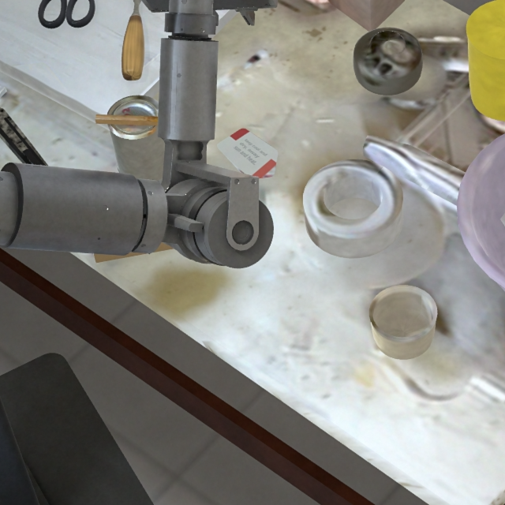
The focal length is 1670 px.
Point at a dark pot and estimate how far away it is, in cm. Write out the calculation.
Position in the image: (381, 69)
Opposite edges: (352, 61), (422, 61)
Size in pixels = 422 - 352 = 70 px
True size ≈ 9.1 cm
Distance = focal length * true size / size in pixels = 1670 * 9.1 / 70 = 217.1 cm
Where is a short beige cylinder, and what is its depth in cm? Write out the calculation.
Position in the image: (390, 311)
Opposite edges: (403, 285), (403, 359)
Size in pixels = 359 - 285 = 74 px
True size ≈ 8.6 cm
Distance = focal length * true size / size in pixels = 1670 * 8.6 / 74 = 194.1 cm
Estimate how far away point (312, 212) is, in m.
1.996
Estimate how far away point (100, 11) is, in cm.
220.8
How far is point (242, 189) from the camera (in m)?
1.639
